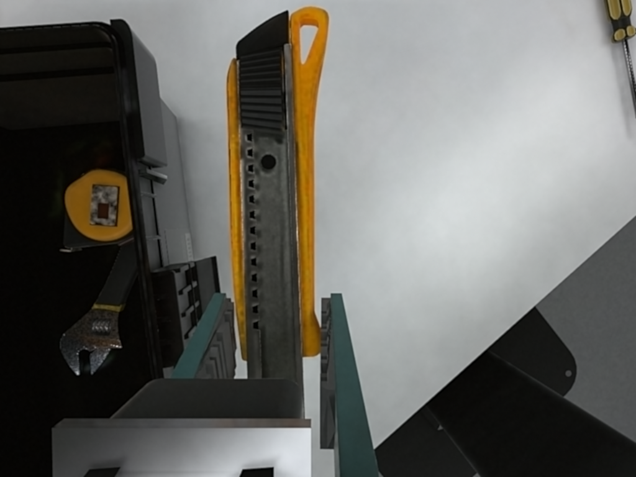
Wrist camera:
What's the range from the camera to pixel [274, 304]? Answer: ~0.135 m
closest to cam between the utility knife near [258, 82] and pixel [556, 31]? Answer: the utility knife near [258, 82]
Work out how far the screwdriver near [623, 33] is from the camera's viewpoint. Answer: ~0.392 m
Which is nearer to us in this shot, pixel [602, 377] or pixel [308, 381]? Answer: pixel [308, 381]
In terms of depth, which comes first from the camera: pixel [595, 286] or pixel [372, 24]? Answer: pixel [372, 24]
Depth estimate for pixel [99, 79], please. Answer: ~0.275 m
